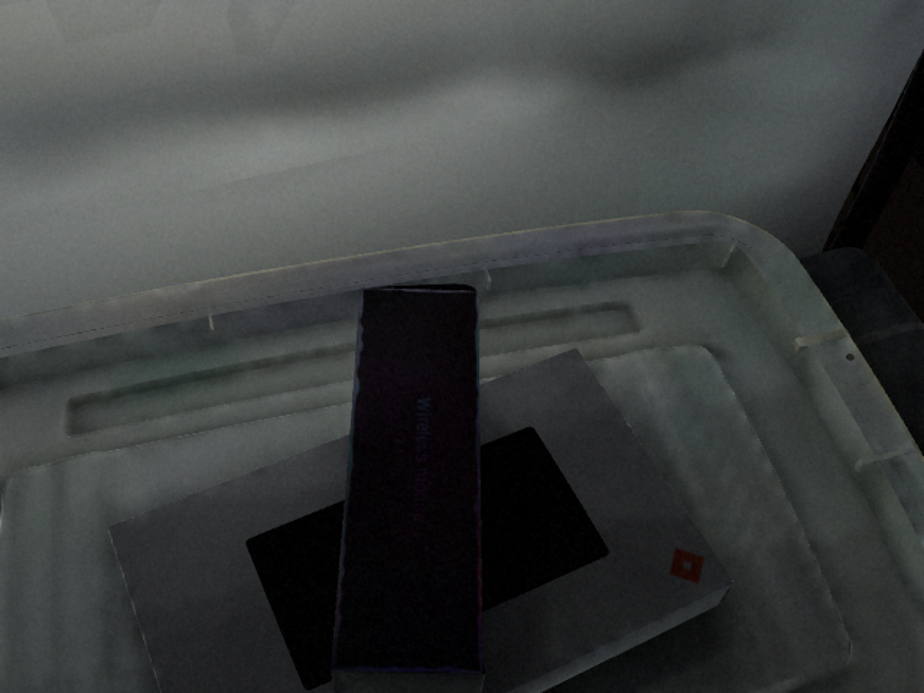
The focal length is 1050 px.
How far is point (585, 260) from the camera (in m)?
0.440
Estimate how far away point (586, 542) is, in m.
0.339
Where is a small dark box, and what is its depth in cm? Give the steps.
Location: (402, 596)
Opposite edges: (345, 487), (480, 487)
Apparent size = 480 − 345 = 135 px
True size ≈ 3.5 cm
Depth = focal length × true size ÷ apparent size = 1050 × 3.5 ÷ 135 = 27.2 cm
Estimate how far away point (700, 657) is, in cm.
34.7
